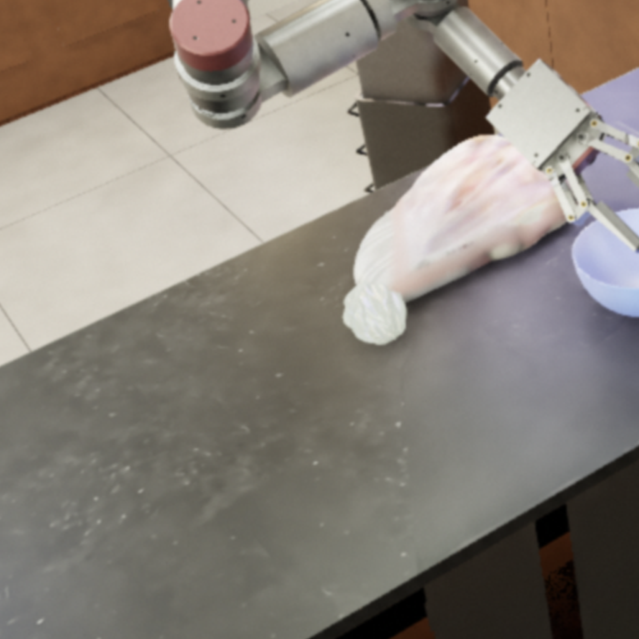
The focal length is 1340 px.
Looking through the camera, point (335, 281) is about 1.63 m away.
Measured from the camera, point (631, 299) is 1.40 m away.
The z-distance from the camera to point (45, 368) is 1.60 m.
